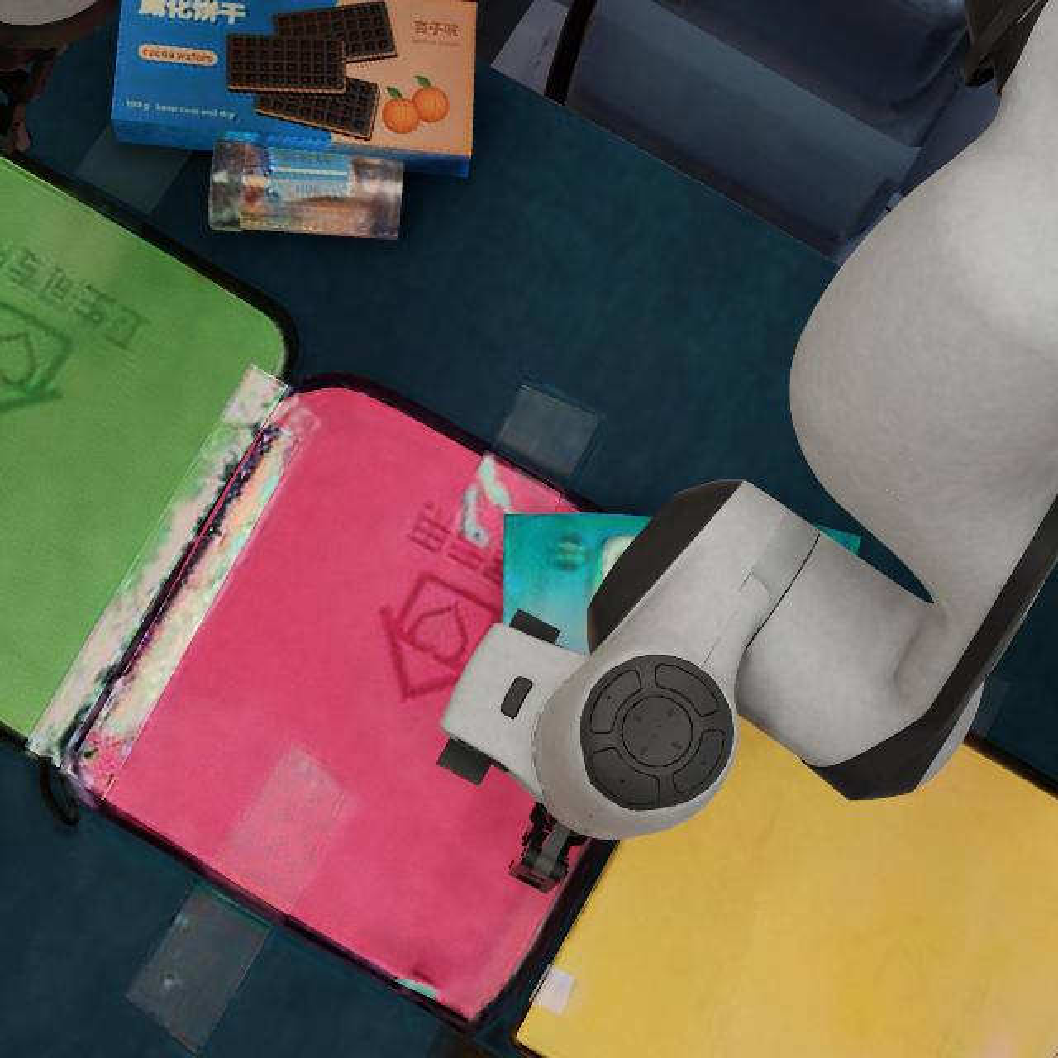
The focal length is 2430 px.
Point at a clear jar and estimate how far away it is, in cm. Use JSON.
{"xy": [372, 185], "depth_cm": 142.8}
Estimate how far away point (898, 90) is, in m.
1.63
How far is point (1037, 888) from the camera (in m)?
1.45
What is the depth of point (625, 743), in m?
1.08
